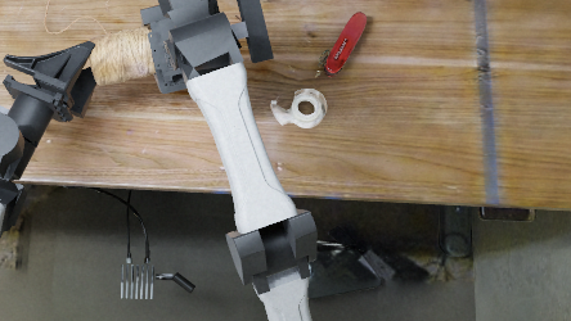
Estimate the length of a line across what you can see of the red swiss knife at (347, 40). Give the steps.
Actual size: about 10.8 cm
Edges: (324, 71), (366, 18)
Apparent size = sqrt((366 - 324)^2 + (71 - 18)^2) = 68 px
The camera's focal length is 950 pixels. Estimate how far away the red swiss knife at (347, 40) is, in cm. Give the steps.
Depth = focal length * actual size / apparent size = 950 * 10.8 / 68 = 150.9 cm
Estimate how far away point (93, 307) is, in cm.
224.7
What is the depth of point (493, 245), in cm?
209.2
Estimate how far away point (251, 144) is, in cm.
103.9
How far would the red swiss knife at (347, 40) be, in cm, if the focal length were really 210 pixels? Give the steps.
Depth = focal length * actual size / apparent size = 210 * 10.8 / 68 = 33.4 cm
